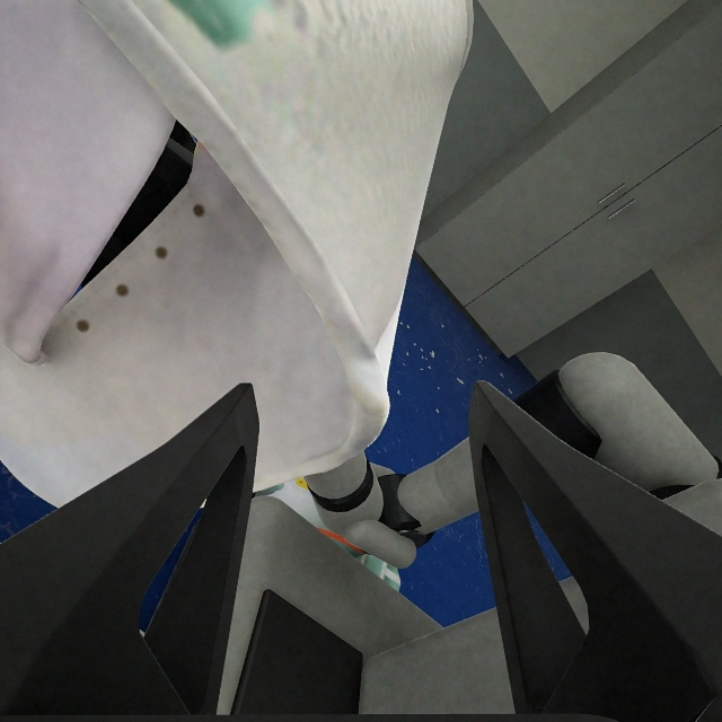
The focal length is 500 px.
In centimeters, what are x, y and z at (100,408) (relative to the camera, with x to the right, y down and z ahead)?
(-10.5, 1.9, 20.2)

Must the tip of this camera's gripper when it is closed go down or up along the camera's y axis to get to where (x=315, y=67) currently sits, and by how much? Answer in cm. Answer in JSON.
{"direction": "up", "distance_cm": 5.5}

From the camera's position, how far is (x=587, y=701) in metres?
0.064

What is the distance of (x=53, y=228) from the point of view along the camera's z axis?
11.1 centimetres

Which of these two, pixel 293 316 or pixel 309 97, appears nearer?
pixel 309 97

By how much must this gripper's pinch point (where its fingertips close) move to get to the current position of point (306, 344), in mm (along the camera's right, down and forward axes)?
(-20, -16, 60)

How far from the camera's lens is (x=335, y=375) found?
6.67 inches

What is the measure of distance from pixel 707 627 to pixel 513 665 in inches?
2.22

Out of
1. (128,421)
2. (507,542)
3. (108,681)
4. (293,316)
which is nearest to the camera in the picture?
(108,681)

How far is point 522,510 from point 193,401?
0.465 ft

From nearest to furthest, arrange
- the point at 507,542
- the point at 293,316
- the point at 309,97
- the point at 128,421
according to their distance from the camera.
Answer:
the point at 309,97, the point at 507,542, the point at 293,316, the point at 128,421

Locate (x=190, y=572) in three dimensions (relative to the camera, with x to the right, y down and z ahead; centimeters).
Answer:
(-3.3, 4.1, 9.8)

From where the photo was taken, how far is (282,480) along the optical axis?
0.194m

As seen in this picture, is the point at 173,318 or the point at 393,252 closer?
the point at 393,252

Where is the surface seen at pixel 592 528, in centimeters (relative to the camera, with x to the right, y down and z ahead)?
(2.8, 2.0, 6.1)

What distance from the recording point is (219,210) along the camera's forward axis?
0.183 meters

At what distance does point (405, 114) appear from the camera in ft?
0.320

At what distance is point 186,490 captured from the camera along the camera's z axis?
7.7cm

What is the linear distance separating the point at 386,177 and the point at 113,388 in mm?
153

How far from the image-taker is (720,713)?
0.044 meters

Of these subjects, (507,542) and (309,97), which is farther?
(507,542)

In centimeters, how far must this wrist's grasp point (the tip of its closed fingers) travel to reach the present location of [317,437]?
6.2

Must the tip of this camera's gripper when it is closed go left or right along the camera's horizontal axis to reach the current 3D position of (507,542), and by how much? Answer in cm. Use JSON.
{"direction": "right", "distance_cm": 2.9}

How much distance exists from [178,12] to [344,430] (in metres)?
0.119

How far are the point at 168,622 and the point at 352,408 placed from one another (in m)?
0.075

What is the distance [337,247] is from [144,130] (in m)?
0.040

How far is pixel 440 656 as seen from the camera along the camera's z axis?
1.540 ft
